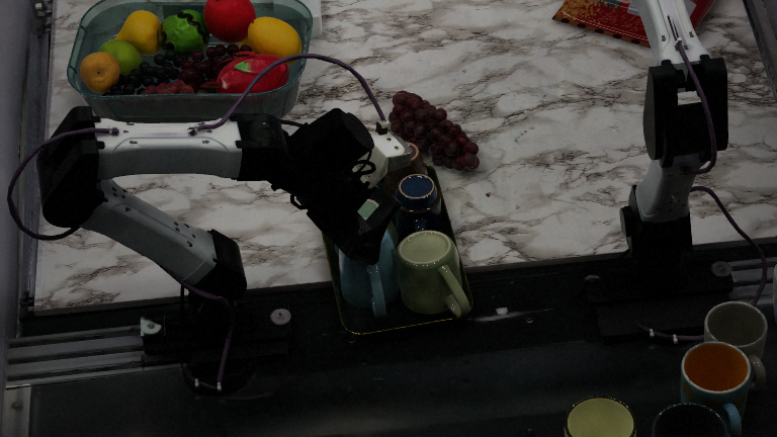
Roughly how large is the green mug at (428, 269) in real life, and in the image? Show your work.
Physical span ≈ 11.5 cm
Opposite edges: (421, 230), (437, 313)
Apparent span = √((437 − 421)² + (313 − 230)²) = 85 px
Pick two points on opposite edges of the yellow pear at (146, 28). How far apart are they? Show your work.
Physical span ≈ 6.3 cm
Opposite edges: (135, 48), (155, 15)
Apparent span = √((155 − 135)² + (48 − 15)²) = 39 px
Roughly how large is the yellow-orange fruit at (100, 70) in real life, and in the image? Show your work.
Physical span ≈ 6.0 cm
Opposite edges: (86, 85), (114, 57)
Apparent span = √((114 − 86)² + (85 − 57)²) = 40 px
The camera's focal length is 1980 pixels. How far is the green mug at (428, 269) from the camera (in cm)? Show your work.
Distance = focal length × physical span / apparent span = 1980 × 11.5 / 85 = 267.9 cm
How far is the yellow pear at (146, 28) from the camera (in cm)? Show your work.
Distance = focal length × physical span / apparent span = 1980 × 6.3 / 39 = 319.8 cm
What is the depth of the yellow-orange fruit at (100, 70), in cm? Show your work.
Distance = focal length × physical span / apparent span = 1980 × 6.0 / 40 = 297.0 cm
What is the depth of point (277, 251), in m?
2.829
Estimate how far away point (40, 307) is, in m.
2.780
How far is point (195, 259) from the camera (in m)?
2.563
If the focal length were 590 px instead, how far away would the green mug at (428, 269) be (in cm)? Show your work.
Distance = focal length × physical span / apparent span = 590 × 11.5 / 85 = 79.8 cm
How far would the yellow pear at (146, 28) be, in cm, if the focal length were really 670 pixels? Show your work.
Distance = focal length × physical span / apparent span = 670 × 6.3 / 39 = 108.2 cm
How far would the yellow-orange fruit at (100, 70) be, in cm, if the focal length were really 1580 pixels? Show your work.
Distance = focal length × physical span / apparent span = 1580 × 6.0 / 40 = 237.0 cm
